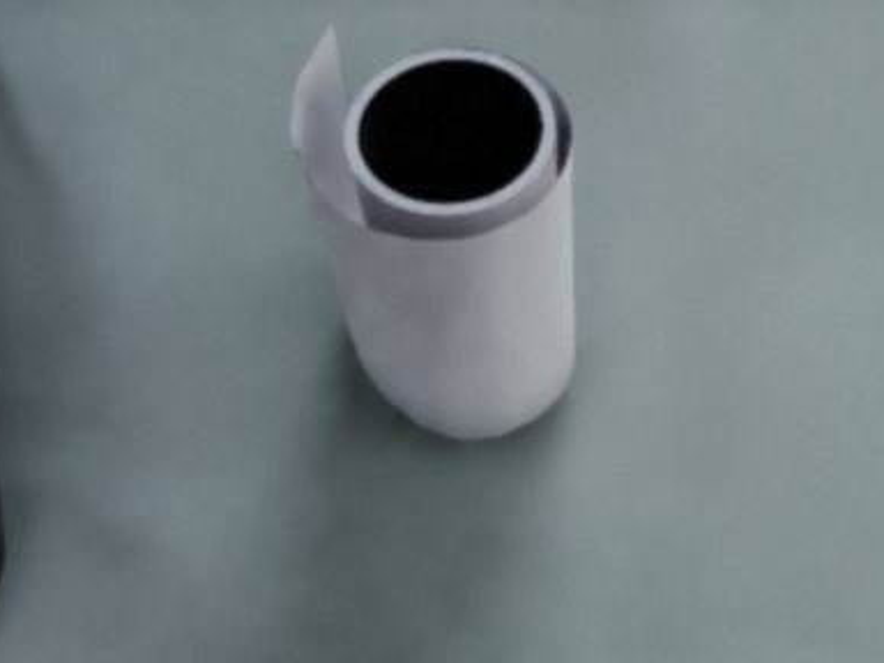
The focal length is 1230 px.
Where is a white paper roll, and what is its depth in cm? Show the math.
Location: (394, 212)
Edge pixels: (322, 235), (570, 230)
Apparent span = sqrt((570 - 322)**2 + (235 - 230)**2) = 248 px
Real span ~ 3.3 cm
Depth = focal length * real span / apparent span = 1230 * 3.3 / 248 = 16.4 cm
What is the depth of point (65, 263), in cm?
22.1
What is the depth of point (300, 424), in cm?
20.4
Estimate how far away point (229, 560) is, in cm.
19.2
